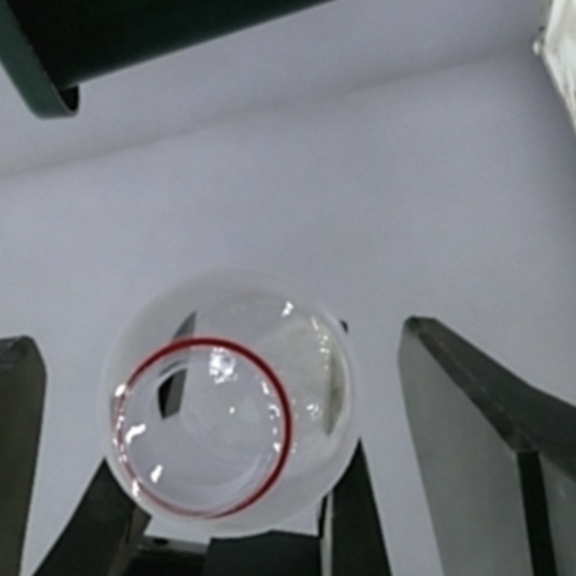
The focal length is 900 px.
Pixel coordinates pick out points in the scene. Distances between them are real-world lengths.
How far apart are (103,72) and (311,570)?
0.183 m

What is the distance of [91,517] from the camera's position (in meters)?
0.271

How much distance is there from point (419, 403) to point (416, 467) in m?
0.645

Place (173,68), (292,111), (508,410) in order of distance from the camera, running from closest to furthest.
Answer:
1. (508,410)
2. (173,68)
3. (292,111)

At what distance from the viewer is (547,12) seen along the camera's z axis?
84.7 cm

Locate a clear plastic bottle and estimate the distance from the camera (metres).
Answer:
[275, 436], 0.147 metres

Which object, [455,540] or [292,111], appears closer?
[455,540]

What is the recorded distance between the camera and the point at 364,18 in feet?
2.684

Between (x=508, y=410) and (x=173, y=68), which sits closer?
(x=508, y=410)

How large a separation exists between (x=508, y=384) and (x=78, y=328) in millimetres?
783

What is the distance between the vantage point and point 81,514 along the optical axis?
27.2 centimetres

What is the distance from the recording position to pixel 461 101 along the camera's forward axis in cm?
89.3

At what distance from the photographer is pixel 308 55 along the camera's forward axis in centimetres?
85.2

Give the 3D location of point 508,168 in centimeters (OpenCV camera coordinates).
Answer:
(20.9, -11.4, 85.5)

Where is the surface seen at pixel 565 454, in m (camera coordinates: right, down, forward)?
(0.026, 0.016, 0.088)

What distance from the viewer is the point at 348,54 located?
861mm

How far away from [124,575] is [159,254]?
1.994 ft

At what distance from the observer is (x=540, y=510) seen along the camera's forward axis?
0.299 ft
